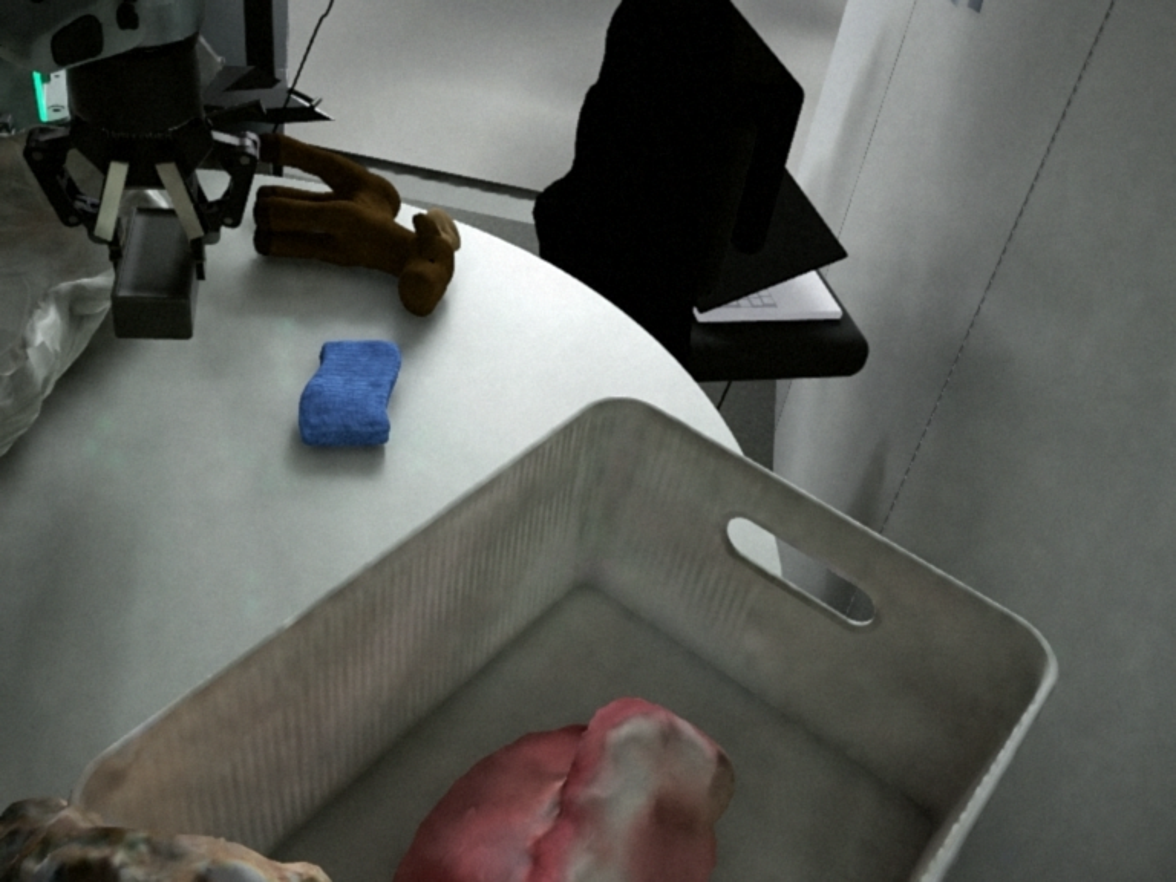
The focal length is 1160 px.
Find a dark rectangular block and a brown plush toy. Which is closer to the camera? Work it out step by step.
Dark rectangular block: pixel (160, 259), depth ≈ 78.0 cm
Brown plush toy: pixel (354, 195), depth ≈ 102.1 cm
Compare the depths: 78.0 < 102.1
Closer to the camera: dark rectangular block
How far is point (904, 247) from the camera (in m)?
1.715
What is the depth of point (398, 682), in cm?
63.0
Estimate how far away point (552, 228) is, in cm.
176.7
